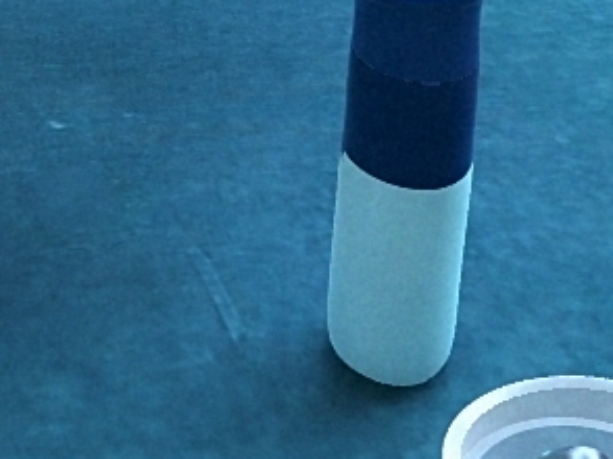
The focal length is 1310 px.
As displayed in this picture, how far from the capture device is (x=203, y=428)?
494 mm

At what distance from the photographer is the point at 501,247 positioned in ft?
1.94

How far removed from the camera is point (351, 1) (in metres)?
0.79

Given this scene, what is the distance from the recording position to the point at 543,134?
0.67 m

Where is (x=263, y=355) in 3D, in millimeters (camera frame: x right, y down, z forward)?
(-17, 51, 529)

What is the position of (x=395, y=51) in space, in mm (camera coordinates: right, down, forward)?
(28, -57, 428)

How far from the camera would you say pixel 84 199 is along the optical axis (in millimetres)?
618

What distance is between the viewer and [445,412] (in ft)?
1.65

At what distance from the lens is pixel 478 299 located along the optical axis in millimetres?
561

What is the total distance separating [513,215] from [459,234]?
144 mm

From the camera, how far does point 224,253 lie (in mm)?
585

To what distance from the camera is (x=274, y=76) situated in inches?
28.17

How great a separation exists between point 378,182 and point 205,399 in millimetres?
117

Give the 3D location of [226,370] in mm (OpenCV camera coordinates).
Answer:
(-32, 57, 522)
